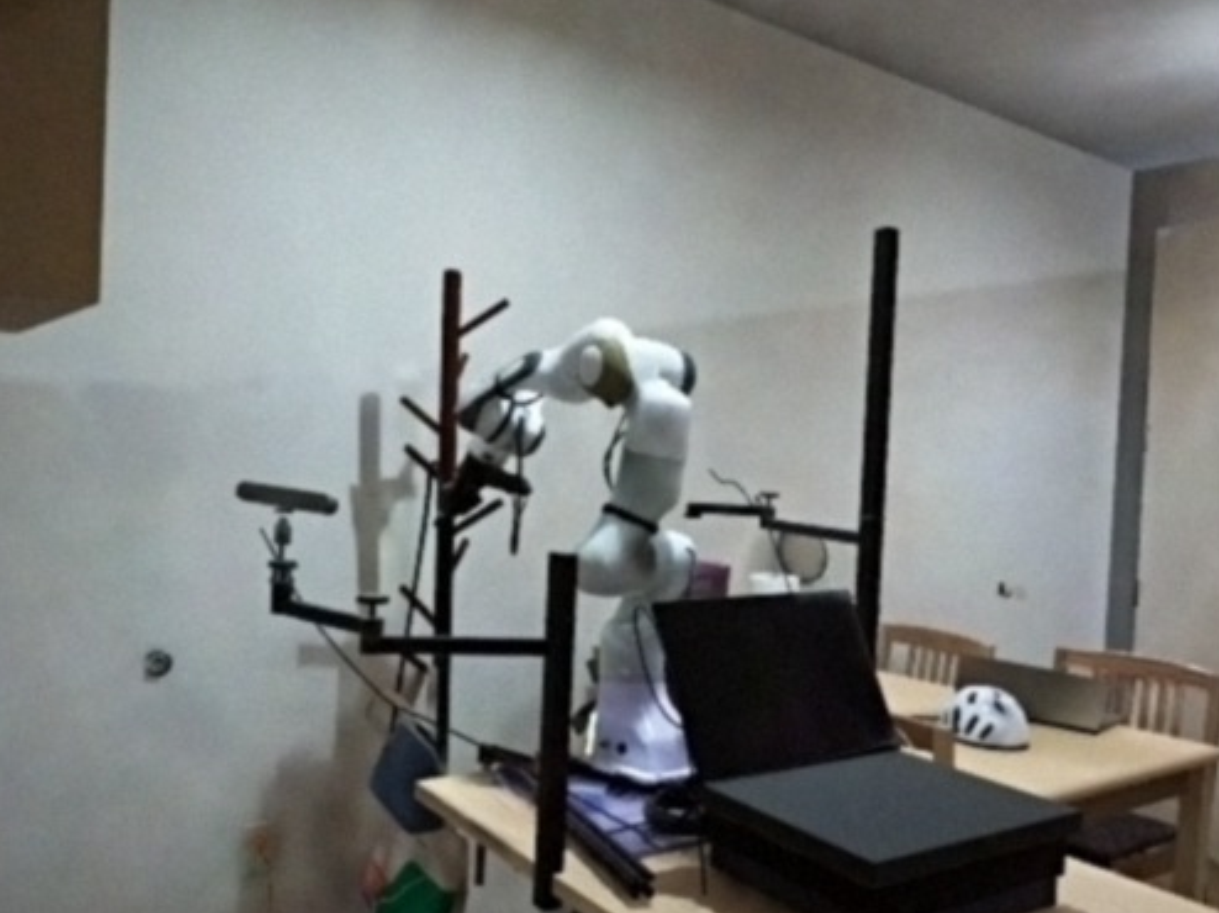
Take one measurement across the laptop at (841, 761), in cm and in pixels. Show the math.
Physical span ~ 48.6 cm
Opposite edges: (670, 599), (952, 866)
Span in the image = sqrt((952 - 670)**2 + (866 - 599)**2) = 388 px
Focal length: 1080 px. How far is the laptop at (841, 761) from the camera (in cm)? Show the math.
Depth = focal length * physical span / span in the image = 1080 * 48.6 / 388 = 135.3 cm
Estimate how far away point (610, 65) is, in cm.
294.2
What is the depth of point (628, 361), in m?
1.772
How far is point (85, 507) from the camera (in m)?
2.195
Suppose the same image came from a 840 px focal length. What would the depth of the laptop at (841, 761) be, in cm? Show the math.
Depth = focal length * physical span / span in the image = 840 * 48.6 / 388 = 105.2 cm
